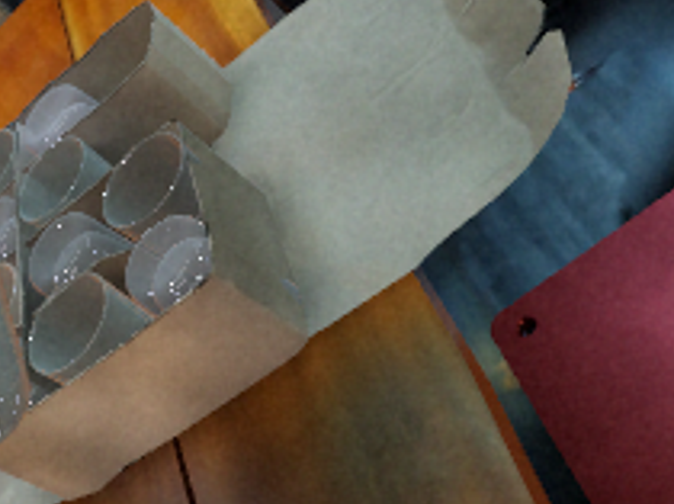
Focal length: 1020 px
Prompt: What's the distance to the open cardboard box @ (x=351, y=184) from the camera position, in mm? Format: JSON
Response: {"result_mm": 467}

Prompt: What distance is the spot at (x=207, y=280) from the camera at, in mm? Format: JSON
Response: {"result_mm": 392}

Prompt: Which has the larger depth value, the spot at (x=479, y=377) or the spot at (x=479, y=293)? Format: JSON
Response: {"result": "spot at (x=479, y=293)"}

